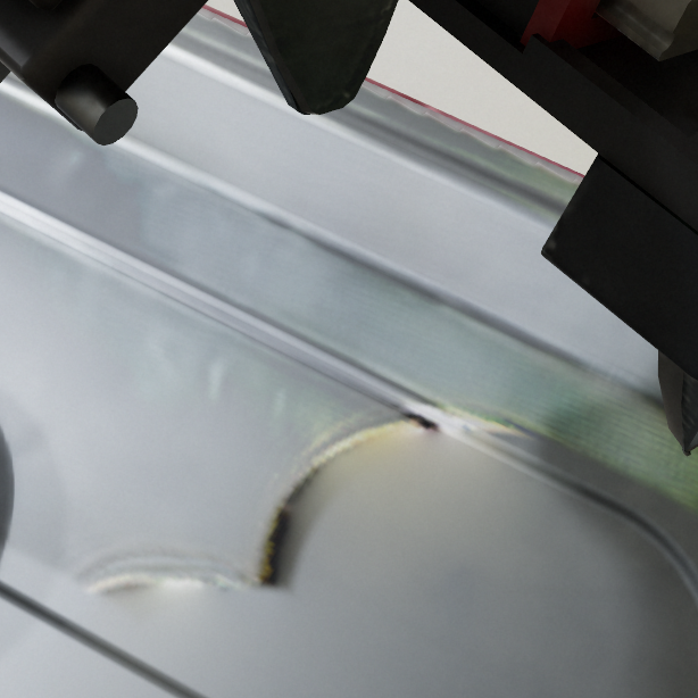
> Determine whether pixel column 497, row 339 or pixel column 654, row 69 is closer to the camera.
pixel column 654, row 69
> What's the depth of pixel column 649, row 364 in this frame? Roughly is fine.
14 inches
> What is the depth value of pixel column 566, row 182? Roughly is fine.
15 inches
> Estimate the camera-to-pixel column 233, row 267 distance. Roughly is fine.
15 inches
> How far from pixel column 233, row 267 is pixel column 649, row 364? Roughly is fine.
4 inches
